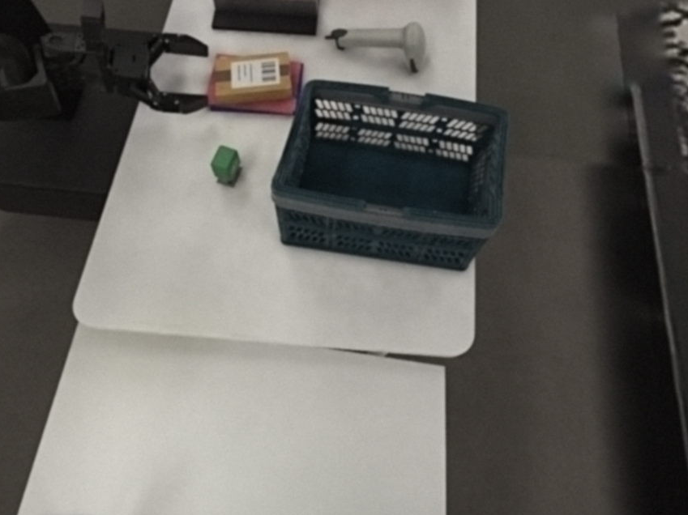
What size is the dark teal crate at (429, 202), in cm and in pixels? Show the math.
Physical span ~ 30.1 cm
Edges: (280, 157), (503, 191)
Span in the image = sqrt((503 - 280)**2 + (191 - 157)**2) = 226 px
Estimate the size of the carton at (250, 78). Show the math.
Physical span ~ 13.5 cm
Edges: (215, 82), (290, 74)
Span in the image = sqrt((290 - 215)**2 + (82 - 74)**2) = 75 px
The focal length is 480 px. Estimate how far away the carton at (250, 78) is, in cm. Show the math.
Depth = focal length * physical span / span in the image = 480 * 13.5 / 75 = 86.4 cm
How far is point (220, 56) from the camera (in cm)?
92.2
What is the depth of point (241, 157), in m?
0.85
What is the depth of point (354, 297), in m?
0.76
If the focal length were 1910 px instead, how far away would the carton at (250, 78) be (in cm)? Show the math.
Depth = focal length * physical span / span in the image = 1910 * 13.5 / 75 = 343.8 cm
